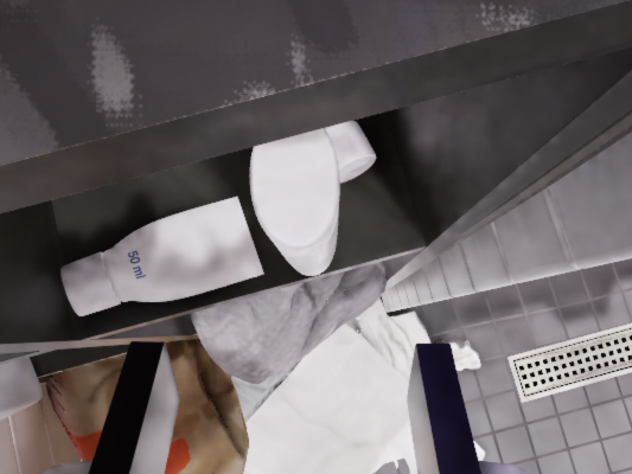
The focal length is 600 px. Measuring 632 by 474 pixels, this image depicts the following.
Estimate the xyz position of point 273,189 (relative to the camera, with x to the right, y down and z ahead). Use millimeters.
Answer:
(-14, -16, 202)

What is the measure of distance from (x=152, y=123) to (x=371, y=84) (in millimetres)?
28

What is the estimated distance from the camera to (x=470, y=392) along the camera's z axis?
921 millimetres

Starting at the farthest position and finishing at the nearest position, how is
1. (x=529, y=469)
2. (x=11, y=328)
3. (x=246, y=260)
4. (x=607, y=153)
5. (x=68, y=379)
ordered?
(x=529, y=469) > (x=68, y=379) > (x=246, y=260) > (x=11, y=328) > (x=607, y=153)

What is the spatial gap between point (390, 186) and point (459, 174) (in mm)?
104

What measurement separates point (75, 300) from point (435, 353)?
0.214 meters

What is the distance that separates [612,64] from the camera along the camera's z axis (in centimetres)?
10.4

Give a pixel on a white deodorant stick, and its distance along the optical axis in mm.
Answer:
[285,185], 202 mm

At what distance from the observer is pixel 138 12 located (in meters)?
0.044

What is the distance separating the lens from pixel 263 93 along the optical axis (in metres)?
0.063

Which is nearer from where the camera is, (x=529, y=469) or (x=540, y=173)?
(x=540, y=173)

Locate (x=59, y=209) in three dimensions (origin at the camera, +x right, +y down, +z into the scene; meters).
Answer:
(-0.137, -0.015, 0.324)

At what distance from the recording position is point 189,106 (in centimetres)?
6.2

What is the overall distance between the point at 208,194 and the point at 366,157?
0.088 meters

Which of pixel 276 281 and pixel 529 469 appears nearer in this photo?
pixel 276 281

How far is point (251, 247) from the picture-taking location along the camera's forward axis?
315mm

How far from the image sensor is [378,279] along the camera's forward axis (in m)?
0.536

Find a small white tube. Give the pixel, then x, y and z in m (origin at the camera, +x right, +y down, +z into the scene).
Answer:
(202,257), at (-0.058, 0.011, 0.307)

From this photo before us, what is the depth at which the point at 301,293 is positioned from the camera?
0.504m
